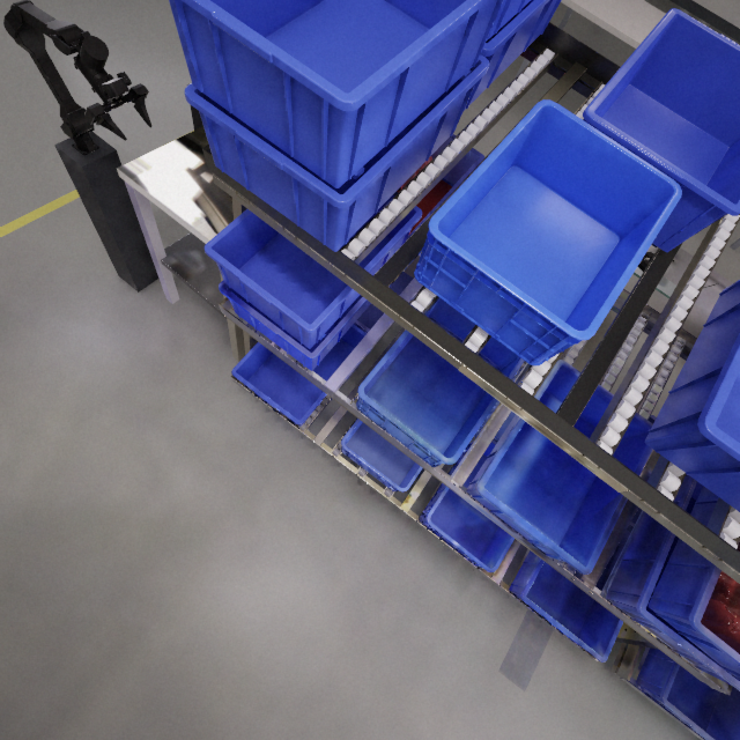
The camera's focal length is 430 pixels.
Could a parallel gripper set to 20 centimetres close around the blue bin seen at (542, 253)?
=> No
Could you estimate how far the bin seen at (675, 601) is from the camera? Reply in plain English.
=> Roughly 101.4 centimetres from the viewpoint.
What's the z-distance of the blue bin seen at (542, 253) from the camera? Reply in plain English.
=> It's roughly 94.4 centimetres from the lens.
